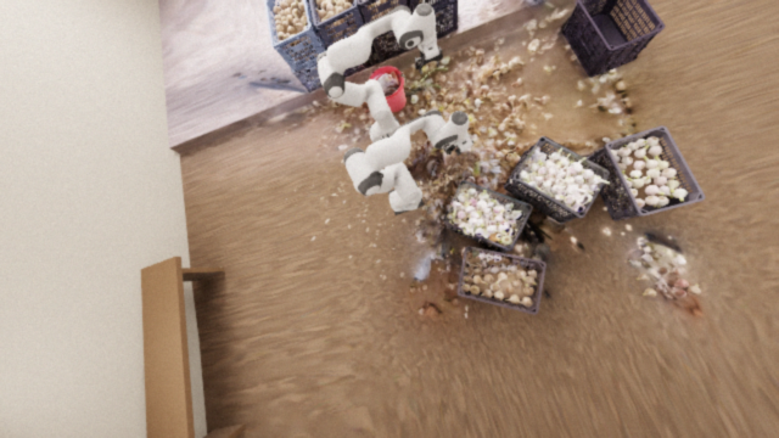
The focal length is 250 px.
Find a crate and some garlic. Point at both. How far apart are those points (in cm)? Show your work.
Crate: pixel (695, 186), depth ≈ 126.3 cm
Garlic: pixel (645, 180), depth ≈ 135.4 cm
Gap across the image ≈ 16.6 cm
Depth gap = 135.4 - 126.3 = 9.1 cm
Total distance = √(gap across the image² + depth gap²) = √(16.6² + 9.1²) = 18.9 cm
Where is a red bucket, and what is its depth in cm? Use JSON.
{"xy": [394, 104], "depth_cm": 184.9}
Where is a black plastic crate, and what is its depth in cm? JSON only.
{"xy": [508, 186], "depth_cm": 156.7}
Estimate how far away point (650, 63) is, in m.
1.591
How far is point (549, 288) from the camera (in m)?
1.535
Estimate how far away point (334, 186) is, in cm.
199.2
